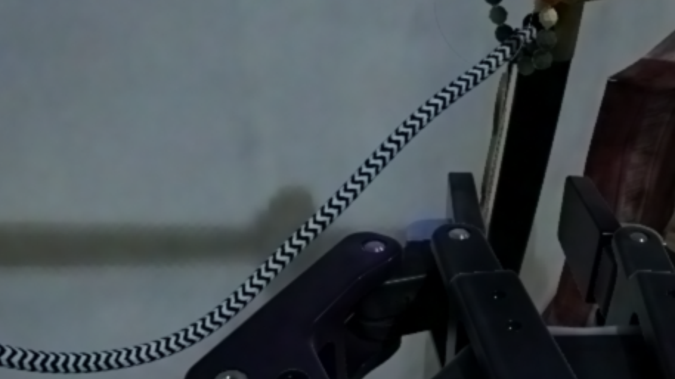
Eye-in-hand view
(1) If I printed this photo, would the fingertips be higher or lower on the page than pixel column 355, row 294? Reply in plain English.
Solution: The fingertips are higher in the photo.
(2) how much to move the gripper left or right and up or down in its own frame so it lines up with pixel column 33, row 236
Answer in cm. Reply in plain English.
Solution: To center pixel column 33, row 236 on the tool axis, the gripper moves 22.6 cm to the left and 5.2 cm down.
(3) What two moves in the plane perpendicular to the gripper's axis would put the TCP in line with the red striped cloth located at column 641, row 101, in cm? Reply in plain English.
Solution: To center the red striped cloth located at column 641, row 101 on the tool axis, the gripper moves 13.0 cm to the right and 2.5 cm down.
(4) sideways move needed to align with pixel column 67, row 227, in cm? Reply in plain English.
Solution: The lateral offset of pixel column 67, row 227 from the gripper fingertips is 21.5 cm to the left.
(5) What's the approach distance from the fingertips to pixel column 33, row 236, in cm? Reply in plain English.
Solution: Counting only the direction the gripper points, pixel column 33, row 236 is ahead of the jaw tips by 6.6 cm.
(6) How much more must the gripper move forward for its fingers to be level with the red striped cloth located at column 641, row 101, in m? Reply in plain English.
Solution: Depth-wise, along the approach, the red striped cloth located at column 641, row 101 lies in front of the fingers by 0.224 m.
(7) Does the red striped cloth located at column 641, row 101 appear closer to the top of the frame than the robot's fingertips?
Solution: Yes.
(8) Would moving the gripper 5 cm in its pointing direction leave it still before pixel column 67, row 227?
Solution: yes
